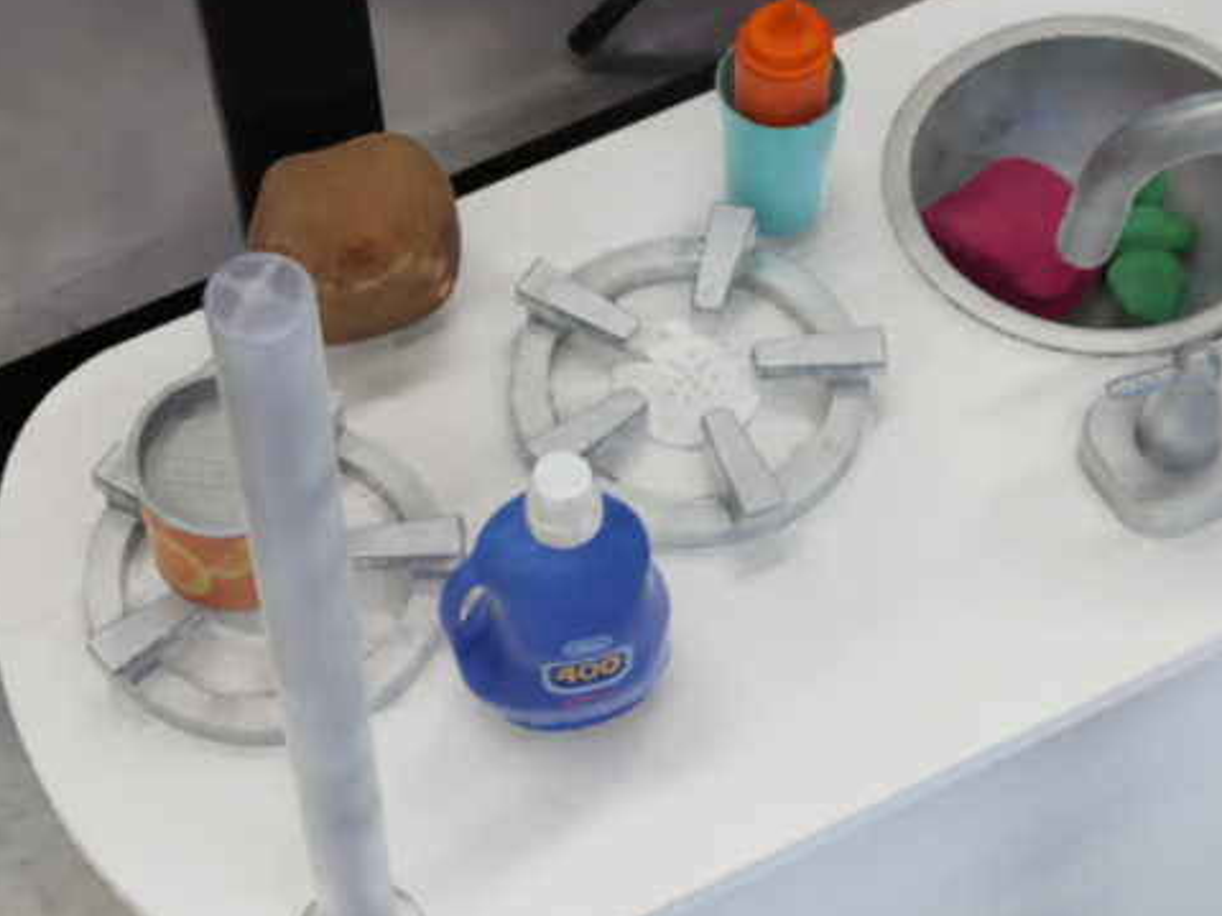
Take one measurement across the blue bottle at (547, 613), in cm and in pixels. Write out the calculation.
Actual size ≈ 7.4 cm
Edge pixels: (451, 650), (660, 571)
Size in pixels = √((660 - 451)² + (650 - 571)²) = 223 px
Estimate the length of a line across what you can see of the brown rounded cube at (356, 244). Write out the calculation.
Actual size ≈ 7.2 cm
Edge pixels: (329, 145), (381, 336)
Size in pixels = √((381 - 329)² + (336 - 145)²) = 198 px
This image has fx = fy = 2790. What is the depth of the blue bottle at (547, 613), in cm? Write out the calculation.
Depth = focal length × actual size / size in pixels = 2790 × 7.4 / 223 = 92.6 cm
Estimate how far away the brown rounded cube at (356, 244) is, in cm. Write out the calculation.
Depth = focal length × actual size / size in pixels = 2790 × 7.2 / 198 = 101.5 cm
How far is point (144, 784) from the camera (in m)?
0.961
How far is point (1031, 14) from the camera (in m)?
1.111
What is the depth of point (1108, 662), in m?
0.964
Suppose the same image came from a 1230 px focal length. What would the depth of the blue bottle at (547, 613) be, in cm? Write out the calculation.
Depth = focal length × actual size / size in pixels = 1230 × 7.4 / 223 = 40.8 cm
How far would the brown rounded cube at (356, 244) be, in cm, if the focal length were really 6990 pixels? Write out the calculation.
Depth = focal length × actual size / size in pixels = 6990 × 7.2 / 198 = 254.2 cm
